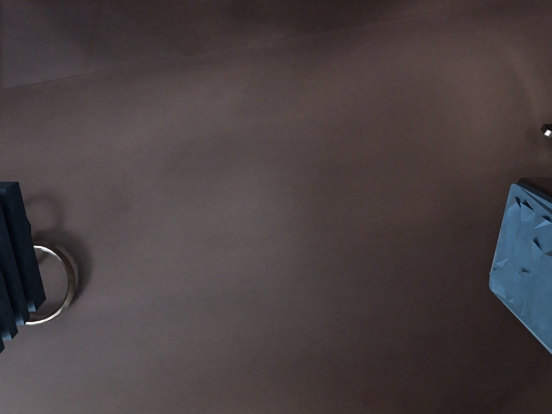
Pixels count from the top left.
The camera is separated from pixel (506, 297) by 7.5 cm.
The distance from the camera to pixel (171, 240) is 11.8 cm.
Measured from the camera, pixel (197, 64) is 12.0 cm away.
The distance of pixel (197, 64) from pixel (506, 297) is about 9.8 cm.
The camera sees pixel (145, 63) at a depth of 11.9 cm.
